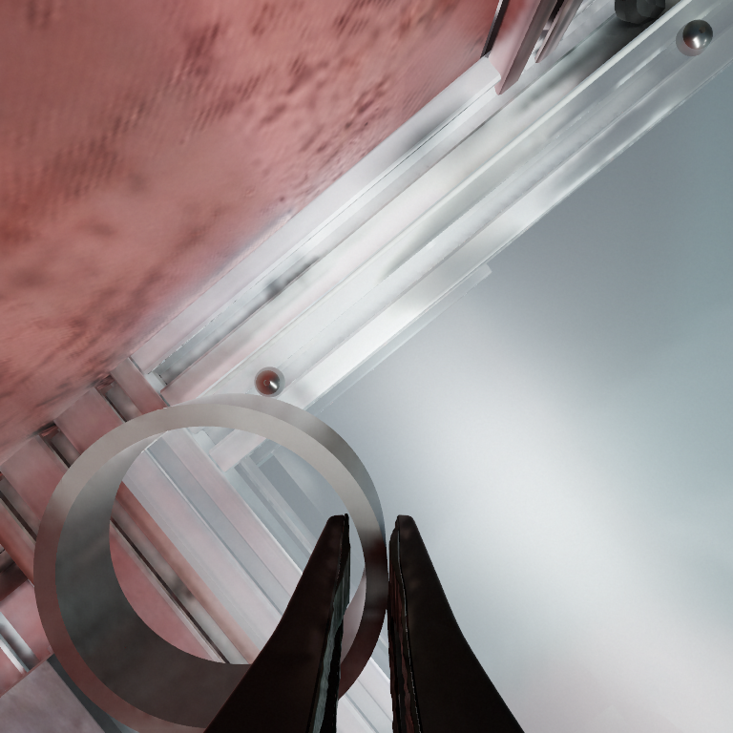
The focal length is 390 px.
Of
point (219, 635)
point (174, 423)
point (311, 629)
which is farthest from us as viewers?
point (219, 635)

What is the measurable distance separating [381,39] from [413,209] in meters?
0.054

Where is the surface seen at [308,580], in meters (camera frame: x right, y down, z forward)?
(-0.010, 0.039, 0.070)

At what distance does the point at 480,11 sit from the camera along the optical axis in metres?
0.119

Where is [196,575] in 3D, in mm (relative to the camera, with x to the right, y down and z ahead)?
(-66, 80, 150)

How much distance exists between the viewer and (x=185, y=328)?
5.86 inches

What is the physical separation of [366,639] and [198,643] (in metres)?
0.101

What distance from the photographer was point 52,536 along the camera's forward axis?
0.087 metres

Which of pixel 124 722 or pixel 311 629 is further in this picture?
pixel 124 722

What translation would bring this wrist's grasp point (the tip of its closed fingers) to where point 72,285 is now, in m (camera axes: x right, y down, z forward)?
(-0.073, -0.061, 0.001)

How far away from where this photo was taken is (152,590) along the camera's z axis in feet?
0.493

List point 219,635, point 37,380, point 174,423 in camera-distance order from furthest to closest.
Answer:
point 219,635 → point 37,380 → point 174,423

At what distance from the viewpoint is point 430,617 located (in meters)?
0.062

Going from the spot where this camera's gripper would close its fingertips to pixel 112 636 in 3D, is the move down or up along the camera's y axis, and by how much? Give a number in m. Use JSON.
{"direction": "down", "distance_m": 0.026}

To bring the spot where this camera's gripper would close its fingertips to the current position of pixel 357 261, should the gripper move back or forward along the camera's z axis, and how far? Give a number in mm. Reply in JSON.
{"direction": "forward", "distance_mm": 51}

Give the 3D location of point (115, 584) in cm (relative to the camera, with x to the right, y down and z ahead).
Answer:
(-6.8, 5.9, 10.5)

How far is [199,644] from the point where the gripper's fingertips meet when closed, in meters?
0.108

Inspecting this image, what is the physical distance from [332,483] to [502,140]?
13.6 cm

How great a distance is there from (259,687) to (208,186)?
10.4 centimetres

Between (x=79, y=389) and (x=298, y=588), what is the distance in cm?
12.5

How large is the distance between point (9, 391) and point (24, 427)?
0.033 metres

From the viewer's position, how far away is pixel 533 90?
14.3 cm

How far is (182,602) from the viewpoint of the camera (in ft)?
0.509

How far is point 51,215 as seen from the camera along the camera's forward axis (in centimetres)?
7.5

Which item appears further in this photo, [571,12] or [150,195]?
[571,12]

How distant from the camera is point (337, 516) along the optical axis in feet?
0.300
